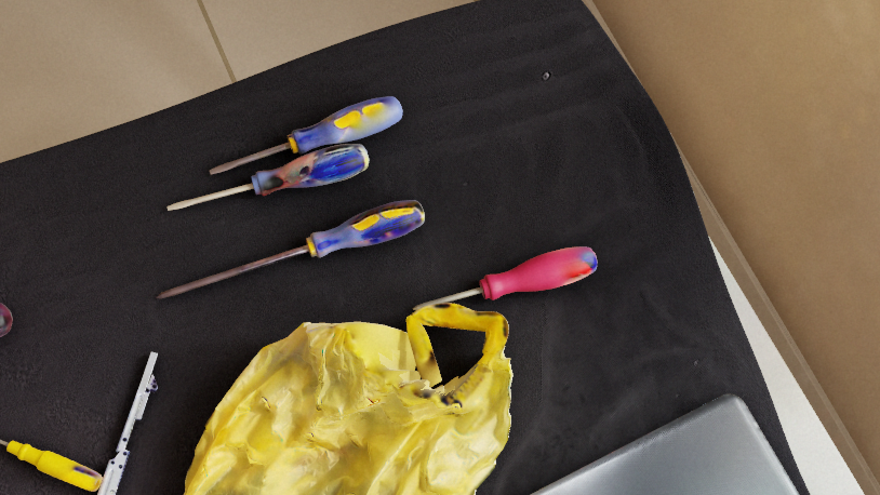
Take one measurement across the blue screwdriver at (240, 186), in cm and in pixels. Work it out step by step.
Physical size ≈ 16.7 cm
Endpoints: (168, 205), (367, 155)
Size in pixels = √((367 − 168)² + (205 − 155)²) = 205 px
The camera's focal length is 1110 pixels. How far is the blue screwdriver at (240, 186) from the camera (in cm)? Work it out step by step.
Distance from the camera = focal length × physical size / size in pixels = 1110 × 16.7 / 205 = 90.4 cm
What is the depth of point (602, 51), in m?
1.026
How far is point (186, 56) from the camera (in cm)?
184.3
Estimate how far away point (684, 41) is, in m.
1.680
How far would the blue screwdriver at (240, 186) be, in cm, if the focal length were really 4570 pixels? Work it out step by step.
Distance from the camera = focal length × physical size / size in pixels = 4570 × 16.7 / 205 = 372.3 cm
